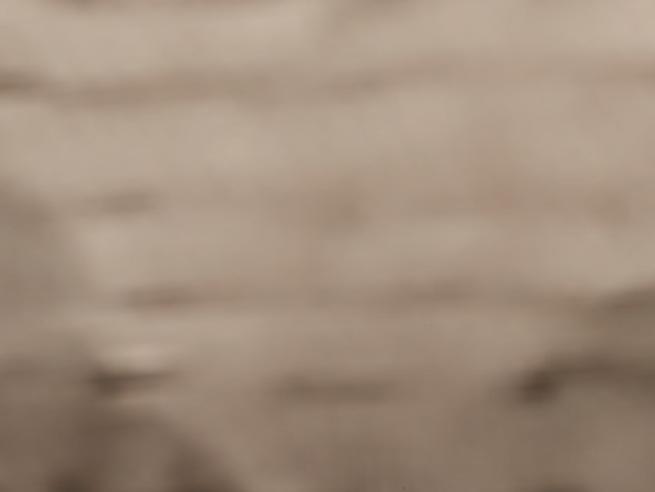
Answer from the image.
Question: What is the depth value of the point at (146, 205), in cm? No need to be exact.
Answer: 9 centimeters, roughly.

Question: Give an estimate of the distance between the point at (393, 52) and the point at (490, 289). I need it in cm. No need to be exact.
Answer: Somewhere around 2 centimeters.

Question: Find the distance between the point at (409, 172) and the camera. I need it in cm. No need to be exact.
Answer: Looks like 9 centimeters.

